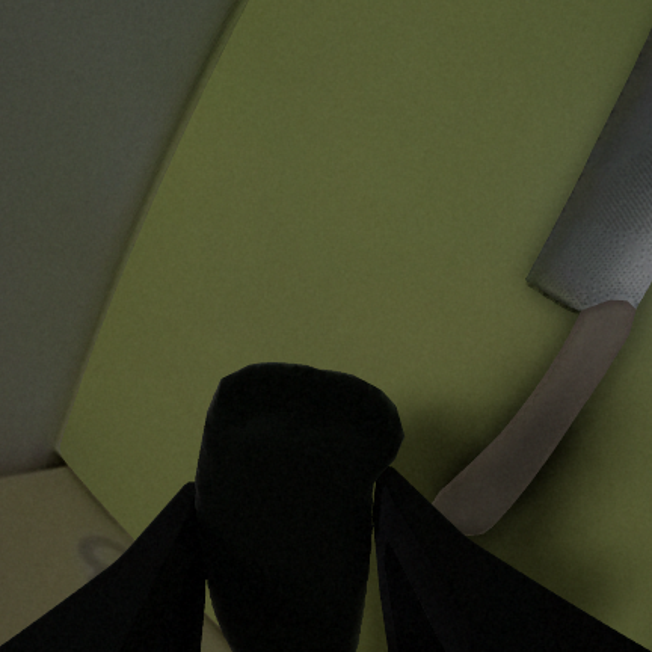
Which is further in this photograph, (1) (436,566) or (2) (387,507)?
(2) (387,507)

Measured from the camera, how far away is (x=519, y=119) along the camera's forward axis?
0.237 metres

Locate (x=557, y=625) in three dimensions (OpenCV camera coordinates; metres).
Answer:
(0.026, 0.033, 0.054)

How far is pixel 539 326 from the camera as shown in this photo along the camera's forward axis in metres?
0.238

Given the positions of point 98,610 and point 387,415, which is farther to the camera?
point 387,415

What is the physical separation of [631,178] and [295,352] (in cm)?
18.5

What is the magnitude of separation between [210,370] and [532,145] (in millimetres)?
211

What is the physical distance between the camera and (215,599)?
10.6 cm

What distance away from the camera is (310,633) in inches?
4.30

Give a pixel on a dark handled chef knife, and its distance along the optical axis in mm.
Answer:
(290, 542), 94 mm

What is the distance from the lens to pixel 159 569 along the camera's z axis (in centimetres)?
7.3

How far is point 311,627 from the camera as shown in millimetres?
108

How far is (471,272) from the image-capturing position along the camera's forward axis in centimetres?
25.2

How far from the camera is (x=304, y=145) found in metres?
0.290

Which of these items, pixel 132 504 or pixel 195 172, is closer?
pixel 195 172

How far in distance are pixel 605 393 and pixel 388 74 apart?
18.3cm

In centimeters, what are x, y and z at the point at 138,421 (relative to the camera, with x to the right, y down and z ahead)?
(-12.2, 6.3, 35.4)

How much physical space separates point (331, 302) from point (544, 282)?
0.349 ft
